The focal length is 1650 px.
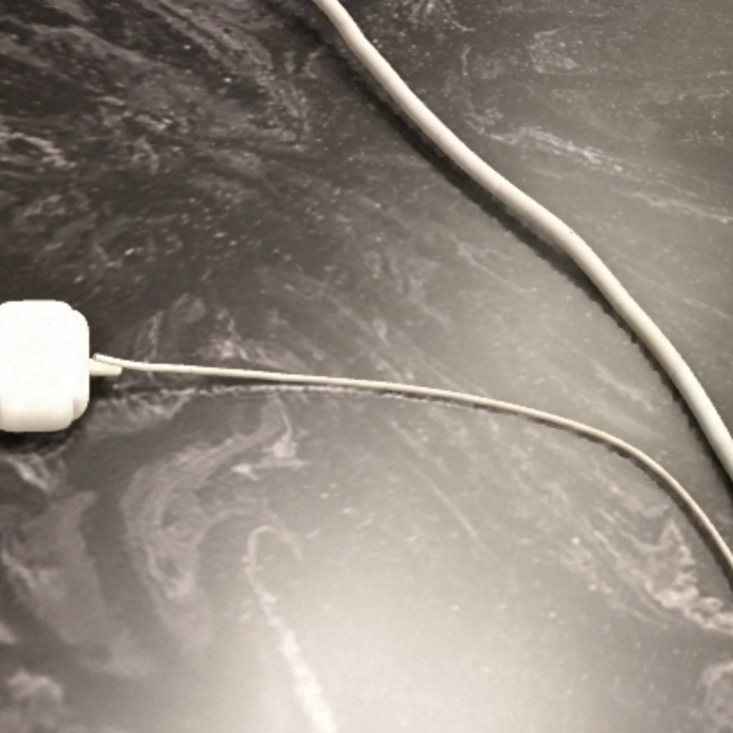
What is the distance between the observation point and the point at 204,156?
0.749m

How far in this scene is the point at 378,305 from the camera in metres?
0.705

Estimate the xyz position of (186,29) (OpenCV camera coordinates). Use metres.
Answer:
(-0.088, -0.164, 0.804)

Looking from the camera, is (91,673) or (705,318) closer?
(91,673)

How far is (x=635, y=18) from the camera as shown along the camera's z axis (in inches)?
33.68

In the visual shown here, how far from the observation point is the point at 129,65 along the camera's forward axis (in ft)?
2.564

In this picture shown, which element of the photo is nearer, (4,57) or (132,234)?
(132,234)

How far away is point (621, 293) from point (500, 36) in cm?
18.1

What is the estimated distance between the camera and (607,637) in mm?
616

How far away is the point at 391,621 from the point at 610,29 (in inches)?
14.75

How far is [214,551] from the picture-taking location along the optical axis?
2.016 feet

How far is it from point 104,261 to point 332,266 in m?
0.098

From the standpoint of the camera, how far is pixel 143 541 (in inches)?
24.13

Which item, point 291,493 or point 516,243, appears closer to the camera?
point 291,493

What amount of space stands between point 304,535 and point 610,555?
0.118 meters

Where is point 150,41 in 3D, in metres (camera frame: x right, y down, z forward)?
(-0.104, -0.157, 0.794)

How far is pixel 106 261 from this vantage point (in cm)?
70.0
